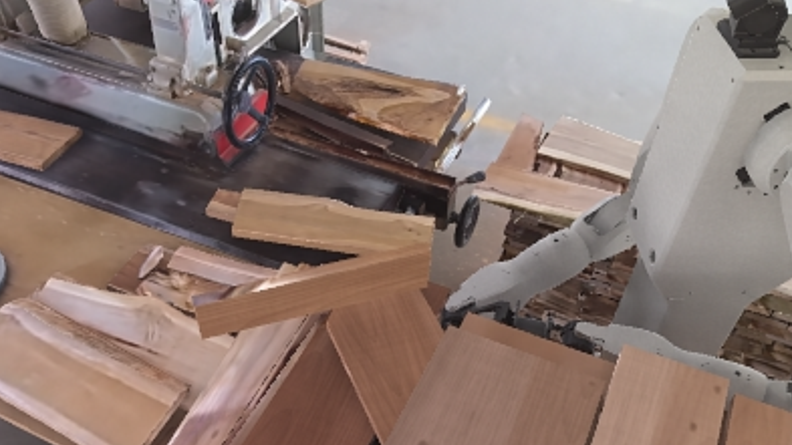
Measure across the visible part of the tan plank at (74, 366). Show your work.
Physical size: about 21.1 cm
Edge pixels: (42, 421), (96, 331)
Apparent size = sqrt((96 - 42)^2 + (421 - 331)^2) = 105 px
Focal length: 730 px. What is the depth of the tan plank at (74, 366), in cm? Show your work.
Distance = focal length * physical size / apparent size = 730 * 21.1 / 105 = 146.7 cm
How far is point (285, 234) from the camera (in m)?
1.711
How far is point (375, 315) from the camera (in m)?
1.130
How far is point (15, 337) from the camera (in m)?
1.503
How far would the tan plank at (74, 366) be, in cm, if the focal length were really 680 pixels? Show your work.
Distance = focal length * physical size / apparent size = 680 * 21.1 / 105 = 136.6 cm
